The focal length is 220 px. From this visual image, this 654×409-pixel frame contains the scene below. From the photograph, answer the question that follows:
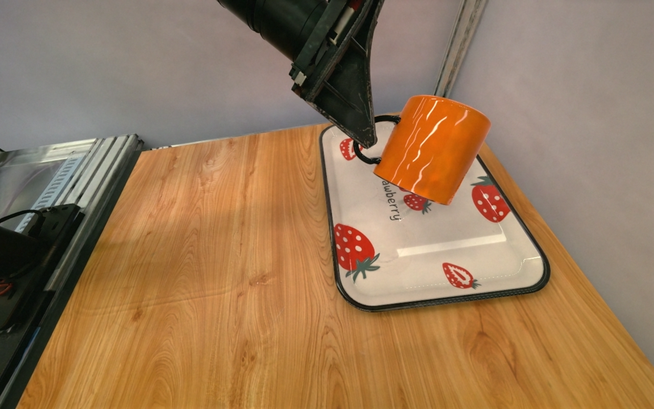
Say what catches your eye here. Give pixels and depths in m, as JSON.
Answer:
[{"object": "orange mug", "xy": [418, 166], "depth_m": 0.206}]

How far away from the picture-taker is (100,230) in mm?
405

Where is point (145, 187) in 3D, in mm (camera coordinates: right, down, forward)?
(-354, -33, 438)

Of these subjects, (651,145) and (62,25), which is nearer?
(651,145)

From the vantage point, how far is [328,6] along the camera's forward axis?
0.576 feet

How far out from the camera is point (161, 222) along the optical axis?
38.8 cm

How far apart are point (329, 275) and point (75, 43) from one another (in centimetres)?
58.0

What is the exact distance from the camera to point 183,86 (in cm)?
46.2

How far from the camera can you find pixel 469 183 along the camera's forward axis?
36.7 cm

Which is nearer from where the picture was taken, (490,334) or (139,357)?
(490,334)

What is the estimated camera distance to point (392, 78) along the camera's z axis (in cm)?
49.8

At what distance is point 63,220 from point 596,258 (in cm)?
78.3

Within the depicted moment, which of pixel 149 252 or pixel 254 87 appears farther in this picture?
pixel 254 87

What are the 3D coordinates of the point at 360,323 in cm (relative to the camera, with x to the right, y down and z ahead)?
(4.1, 14.6, 27.6)

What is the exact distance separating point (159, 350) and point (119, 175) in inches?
15.91

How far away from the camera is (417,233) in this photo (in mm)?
328

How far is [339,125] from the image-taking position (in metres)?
0.218

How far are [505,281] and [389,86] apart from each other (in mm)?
441
